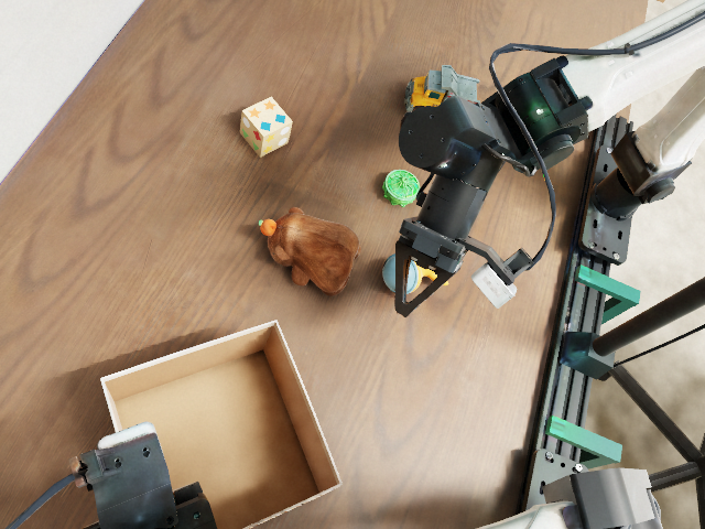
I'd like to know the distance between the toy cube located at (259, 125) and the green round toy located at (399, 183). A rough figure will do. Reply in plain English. Just about 21 centimeters.
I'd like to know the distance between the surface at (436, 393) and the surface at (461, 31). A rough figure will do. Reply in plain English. Just about 64 centimeters.
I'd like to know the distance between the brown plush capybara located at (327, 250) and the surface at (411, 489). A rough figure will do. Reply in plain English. Just about 30 centimeters.
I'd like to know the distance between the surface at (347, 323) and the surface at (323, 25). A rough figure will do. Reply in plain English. Just about 51 centimeters.
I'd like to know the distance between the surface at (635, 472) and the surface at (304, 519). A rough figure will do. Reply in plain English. Just about 44 centimeters.
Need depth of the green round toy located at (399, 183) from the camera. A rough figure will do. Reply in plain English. It's 89 centimeters away.
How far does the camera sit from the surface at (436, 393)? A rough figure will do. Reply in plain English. 79 centimeters from the camera.
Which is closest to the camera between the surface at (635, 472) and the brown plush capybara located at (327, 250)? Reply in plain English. Looks like the surface at (635, 472).
